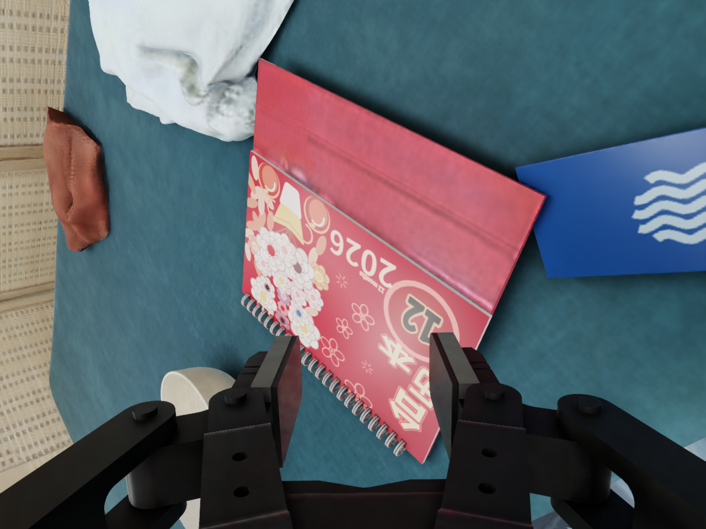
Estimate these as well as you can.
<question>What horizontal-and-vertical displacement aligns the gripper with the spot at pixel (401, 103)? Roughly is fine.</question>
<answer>right 1in; up 4in</answer>
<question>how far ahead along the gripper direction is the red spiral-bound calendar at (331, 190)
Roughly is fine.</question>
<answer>7in</answer>
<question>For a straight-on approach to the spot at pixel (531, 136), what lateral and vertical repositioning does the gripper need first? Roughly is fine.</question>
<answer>right 3in; up 3in</answer>
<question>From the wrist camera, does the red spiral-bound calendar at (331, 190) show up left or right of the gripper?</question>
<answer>left</answer>
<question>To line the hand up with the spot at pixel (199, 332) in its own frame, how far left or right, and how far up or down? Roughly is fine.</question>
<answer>left 7in; down 5in</answer>
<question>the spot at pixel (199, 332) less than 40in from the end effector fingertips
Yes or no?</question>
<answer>yes</answer>
